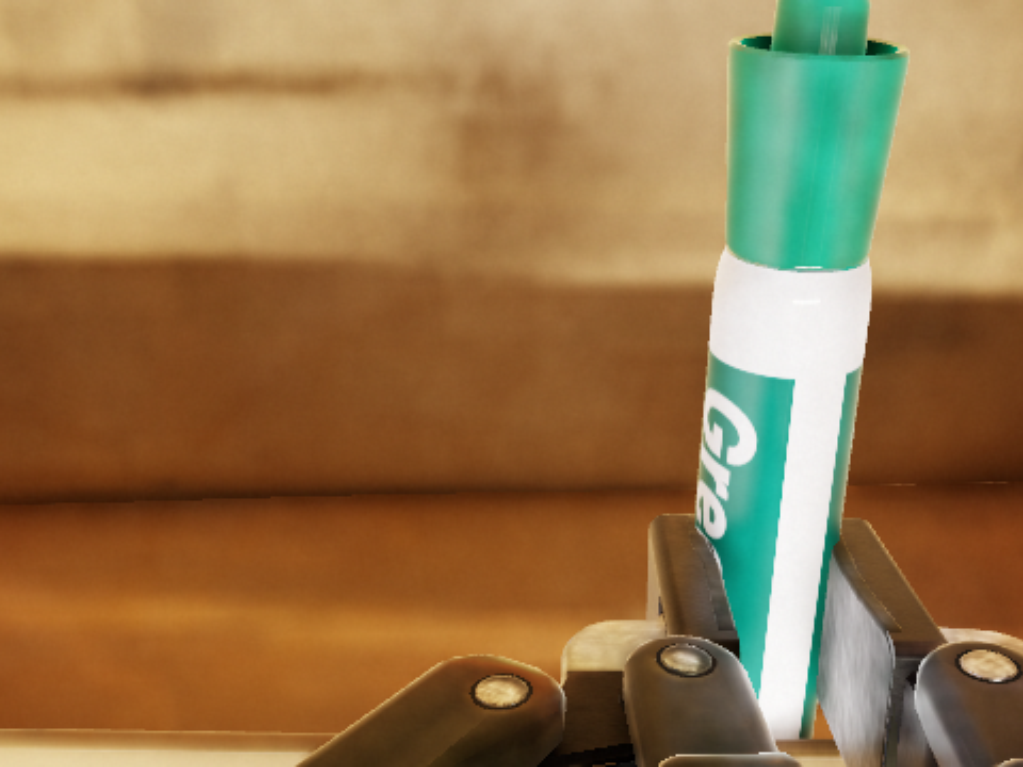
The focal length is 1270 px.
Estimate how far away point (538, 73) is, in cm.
27.7
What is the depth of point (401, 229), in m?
0.303
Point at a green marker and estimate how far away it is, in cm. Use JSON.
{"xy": [804, 416], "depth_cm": 14.4}
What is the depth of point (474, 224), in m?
0.304
